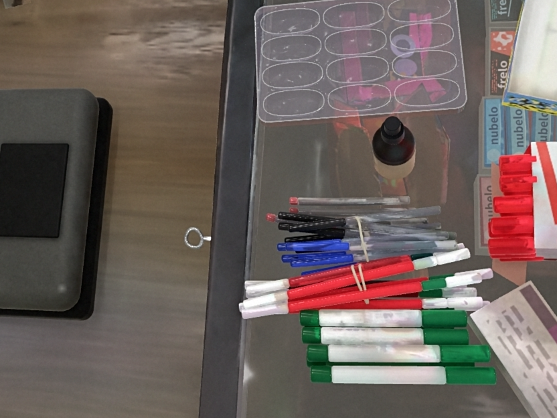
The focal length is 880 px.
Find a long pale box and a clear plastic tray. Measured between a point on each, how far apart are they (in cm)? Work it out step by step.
Long pale box: at (533, 378), depth ≈ 70.5 cm
Clear plastic tray: at (305, 73), depth ≈ 85.6 cm
Gap across the image ≈ 30.6 cm
Depth gap = 85.6 - 70.5 = 15.1 cm
Straight-line distance = √(gap across the image² + depth gap²) = √(30.6² + 15.1²) = 34.1 cm
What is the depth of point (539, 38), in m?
0.816
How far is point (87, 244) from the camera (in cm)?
183.7
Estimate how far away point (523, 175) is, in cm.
74.2
